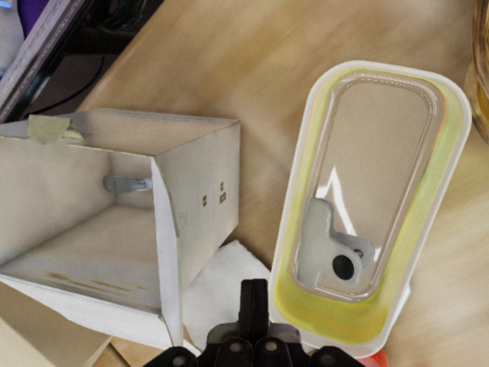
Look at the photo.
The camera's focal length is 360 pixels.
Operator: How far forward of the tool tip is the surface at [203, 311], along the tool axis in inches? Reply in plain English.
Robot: Counting only the direction the gripper points, the surface at [203, 311] is ahead of the jaw tips by 8.5 in.
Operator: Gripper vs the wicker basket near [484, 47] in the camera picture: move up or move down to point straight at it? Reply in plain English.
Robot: In my own camera frame, to point at the wicker basket near [484, 47] I have to go up.
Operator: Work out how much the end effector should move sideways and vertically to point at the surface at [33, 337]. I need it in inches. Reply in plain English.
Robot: Aligning the claw with the surface at [33, 337] in the gripper frame takes 9.8 in left and 7.4 in down.
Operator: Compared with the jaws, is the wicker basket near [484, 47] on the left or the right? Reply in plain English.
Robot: Aligning the TCP with the wicker basket near [484, 47] requires a shift to the right.
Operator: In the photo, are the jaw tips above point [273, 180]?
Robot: No.
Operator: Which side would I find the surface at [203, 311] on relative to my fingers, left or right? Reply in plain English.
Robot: Relative to the end effector, the surface at [203, 311] falls on the left.
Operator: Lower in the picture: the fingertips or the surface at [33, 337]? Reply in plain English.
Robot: In the picture, the surface at [33, 337] appears lower than the fingertips.
